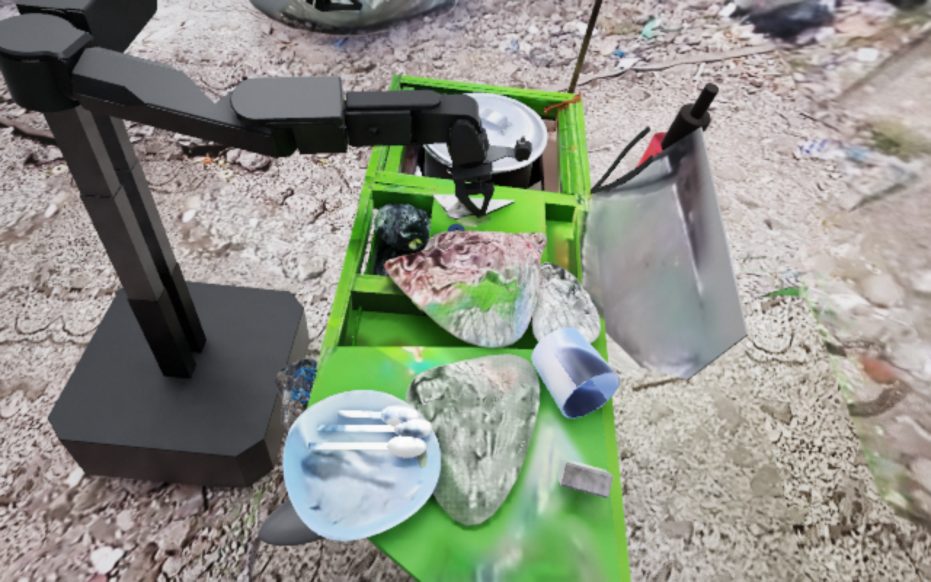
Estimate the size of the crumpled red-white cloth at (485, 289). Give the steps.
Physical size ≈ 22.2 cm
Edges: (400, 289), (537, 289)
Apparent size = 537 − 400 = 137 px
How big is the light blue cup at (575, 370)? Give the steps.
Physical size ≈ 13.4 cm
Edges: (552, 331), (598, 408)
Apparent size = √((598 − 552)² + (408 − 331)²) = 90 px
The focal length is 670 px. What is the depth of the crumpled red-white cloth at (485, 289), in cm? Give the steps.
Depth = focal length × physical size ÷ apparent size = 670 × 22.2 ÷ 137 = 108.6 cm
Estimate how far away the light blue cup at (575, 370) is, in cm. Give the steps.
Depth = focal length × physical size ÷ apparent size = 670 × 13.4 ÷ 90 = 99.8 cm
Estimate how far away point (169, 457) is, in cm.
185.2
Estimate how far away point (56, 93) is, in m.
1.050
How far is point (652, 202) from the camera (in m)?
1.144
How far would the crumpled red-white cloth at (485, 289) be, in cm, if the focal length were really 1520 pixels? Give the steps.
Depth = focal length × physical size ÷ apparent size = 1520 × 22.2 ÷ 137 = 246.3 cm
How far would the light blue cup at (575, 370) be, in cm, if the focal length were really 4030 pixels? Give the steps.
Depth = focal length × physical size ÷ apparent size = 4030 × 13.4 ÷ 90 = 600.0 cm
